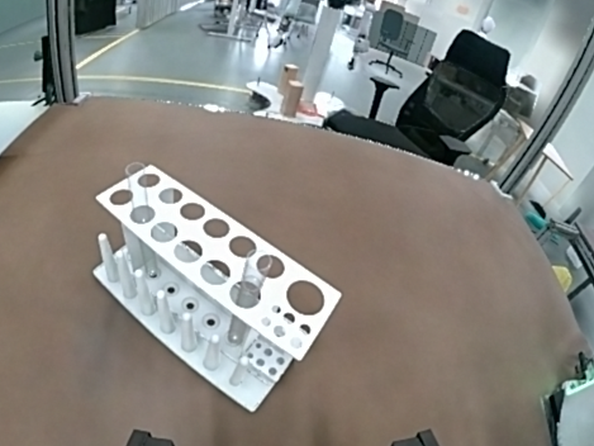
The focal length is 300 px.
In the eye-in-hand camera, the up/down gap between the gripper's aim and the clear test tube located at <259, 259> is 3.2 cm up.
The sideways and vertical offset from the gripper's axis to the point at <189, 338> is 7.6 cm left and 5.7 cm down.
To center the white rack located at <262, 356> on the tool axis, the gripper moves 1.4 cm left and 8.6 cm down.
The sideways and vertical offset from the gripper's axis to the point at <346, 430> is 6.7 cm right and 15.5 cm down.
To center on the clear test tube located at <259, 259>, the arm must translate left.
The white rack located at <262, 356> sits 18.2 cm from the gripper's fingertips.
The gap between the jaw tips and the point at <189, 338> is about 17.2 cm.
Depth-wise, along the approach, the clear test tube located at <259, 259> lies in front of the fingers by 10.3 cm.
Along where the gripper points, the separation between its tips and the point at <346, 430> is 12.0 cm.
